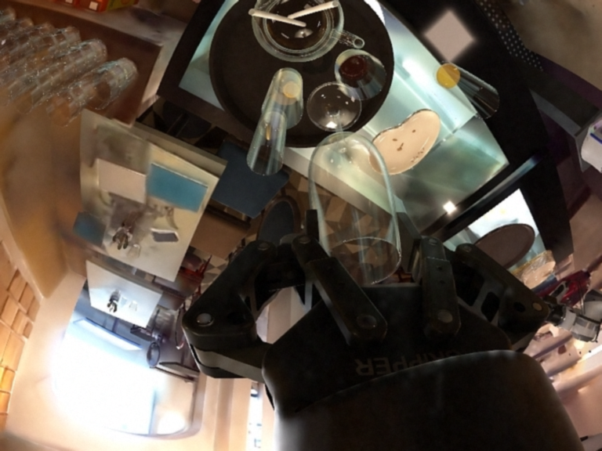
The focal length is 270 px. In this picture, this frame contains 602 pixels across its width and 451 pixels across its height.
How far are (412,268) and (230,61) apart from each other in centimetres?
50.4

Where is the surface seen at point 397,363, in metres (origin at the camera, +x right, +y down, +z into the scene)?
(0.027, 0.038, 0.065)

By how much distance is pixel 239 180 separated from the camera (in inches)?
62.24

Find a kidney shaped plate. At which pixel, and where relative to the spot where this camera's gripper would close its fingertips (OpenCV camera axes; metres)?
(416, 138), offset (0.229, -0.195, 0.388)

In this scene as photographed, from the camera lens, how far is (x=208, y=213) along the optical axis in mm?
1821

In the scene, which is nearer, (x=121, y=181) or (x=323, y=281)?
(x=323, y=281)

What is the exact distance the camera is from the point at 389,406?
34mm

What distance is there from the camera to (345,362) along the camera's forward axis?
0.218 ft

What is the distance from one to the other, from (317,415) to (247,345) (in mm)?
42

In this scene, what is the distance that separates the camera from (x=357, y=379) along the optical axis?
61 millimetres

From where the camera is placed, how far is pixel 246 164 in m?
1.49

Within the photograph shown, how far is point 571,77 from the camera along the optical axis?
87.8 cm

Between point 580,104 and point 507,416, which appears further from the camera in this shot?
point 580,104

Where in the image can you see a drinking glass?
(368, 67)

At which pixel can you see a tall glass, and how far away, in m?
[442,73], 0.413 m

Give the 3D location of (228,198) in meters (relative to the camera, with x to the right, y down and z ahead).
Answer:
(-0.463, -0.173, 1.687)

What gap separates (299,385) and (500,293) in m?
0.09

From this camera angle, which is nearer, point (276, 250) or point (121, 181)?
point (276, 250)

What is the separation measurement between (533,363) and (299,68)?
543mm

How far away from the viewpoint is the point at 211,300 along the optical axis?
0.277 ft
